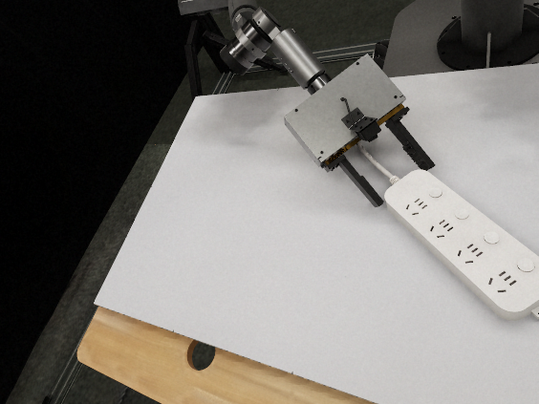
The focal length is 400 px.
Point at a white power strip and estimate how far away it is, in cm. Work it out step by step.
Pixel: (443, 214)
Edges: (447, 268), (490, 219)
Apparent span = sqrt((490 - 447)**2 + (268 - 219)**2) = 65 px
Real span ~ 7.3 cm
Depth = focal length * real span / apparent span = 400 * 7.3 / 65 = 44.9 cm
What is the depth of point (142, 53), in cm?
208.0
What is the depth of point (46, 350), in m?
1.605
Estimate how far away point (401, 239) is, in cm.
52.3
